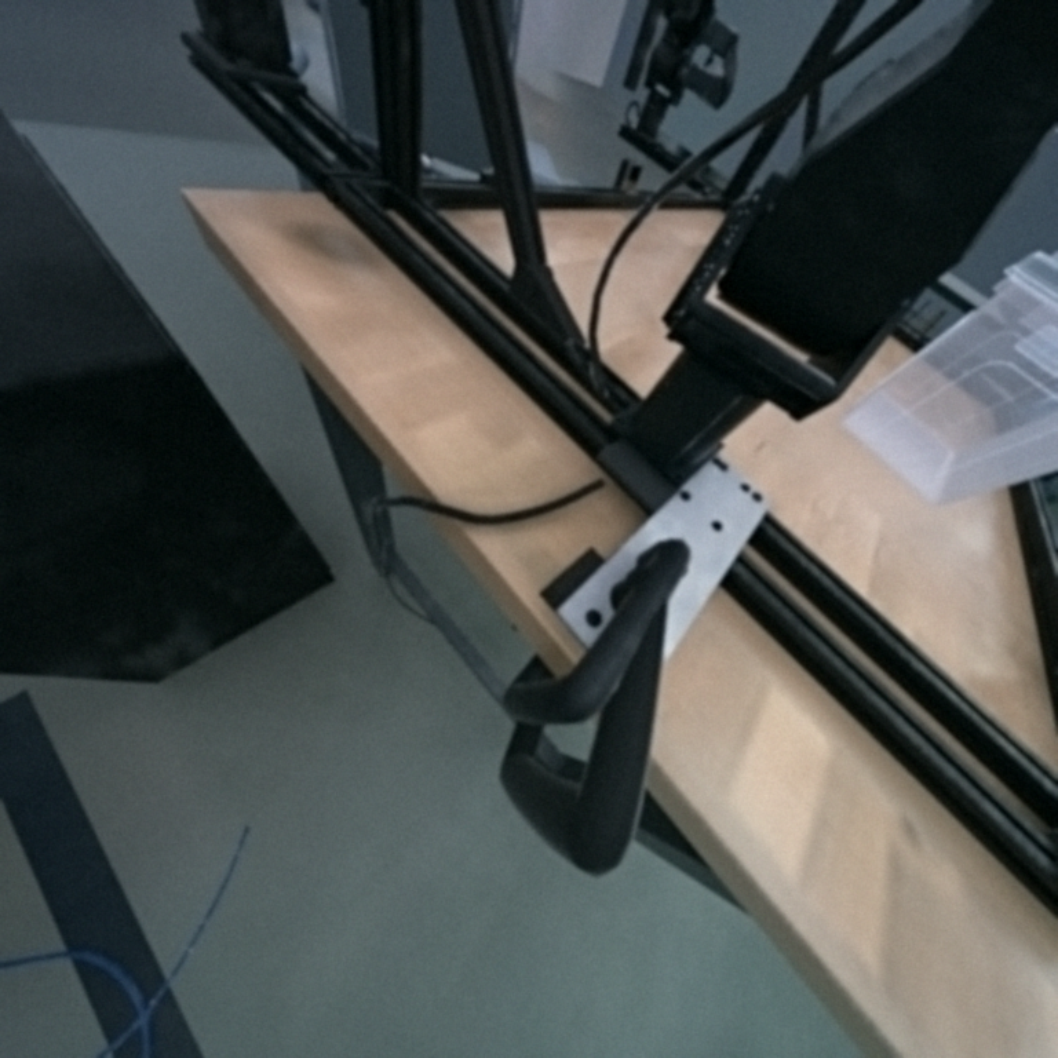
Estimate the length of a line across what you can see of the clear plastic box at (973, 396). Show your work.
Actual size ≈ 15.6 cm
Opposite edges: (930, 344), (1039, 475)
Size in pixels = sqrt((1039 - 930)^2 + (475 - 344)^2) = 170 px
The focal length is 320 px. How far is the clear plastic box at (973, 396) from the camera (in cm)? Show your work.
Depth = focal length * actual size / size in pixels = 320 * 15.6 / 170 = 29.4 cm
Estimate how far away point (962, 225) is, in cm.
11.0
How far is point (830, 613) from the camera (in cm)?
22.6
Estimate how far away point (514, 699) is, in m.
0.161
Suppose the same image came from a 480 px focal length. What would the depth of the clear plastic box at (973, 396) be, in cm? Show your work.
Depth = focal length * actual size / size in pixels = 480 * 15.6 / 170 = 44.0 cm
